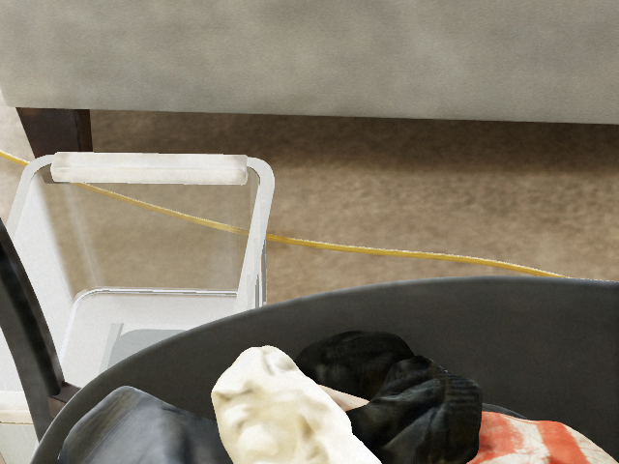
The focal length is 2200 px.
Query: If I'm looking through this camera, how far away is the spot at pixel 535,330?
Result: 1.46 m.
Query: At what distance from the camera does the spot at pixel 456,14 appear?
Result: 2.03 m.
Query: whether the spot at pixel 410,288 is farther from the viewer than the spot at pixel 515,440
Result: Yes.
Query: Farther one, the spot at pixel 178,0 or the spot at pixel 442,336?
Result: The spot at pixel 178,0.
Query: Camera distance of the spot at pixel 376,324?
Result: 1.47 m.
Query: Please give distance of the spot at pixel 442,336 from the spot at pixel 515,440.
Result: 0.21 m.
